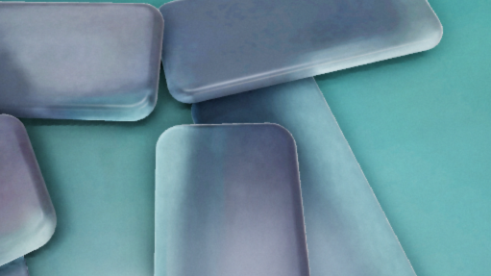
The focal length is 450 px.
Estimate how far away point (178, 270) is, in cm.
15.4
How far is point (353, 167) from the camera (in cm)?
17.4
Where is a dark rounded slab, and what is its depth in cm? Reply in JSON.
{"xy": [212, 269], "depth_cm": 15.4}
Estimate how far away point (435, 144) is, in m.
0.182
